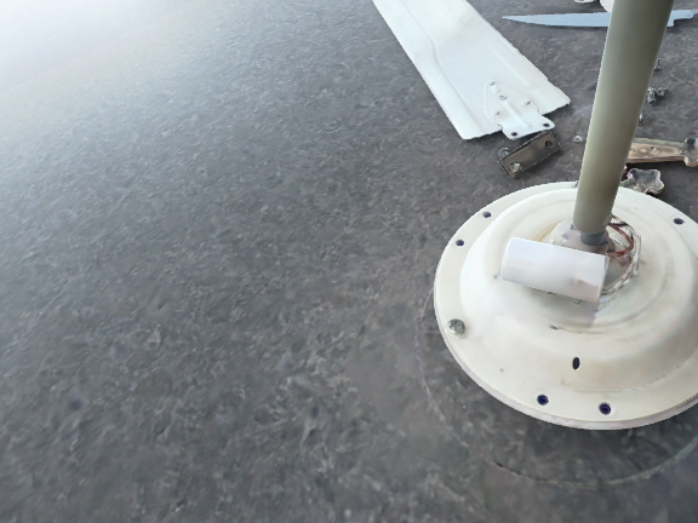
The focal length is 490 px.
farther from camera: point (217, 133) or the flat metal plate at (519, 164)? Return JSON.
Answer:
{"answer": "point (217, 133)"}
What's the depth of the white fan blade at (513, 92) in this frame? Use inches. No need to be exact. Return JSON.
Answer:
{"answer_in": 20}
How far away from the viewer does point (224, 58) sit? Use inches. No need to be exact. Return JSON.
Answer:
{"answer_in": 30}
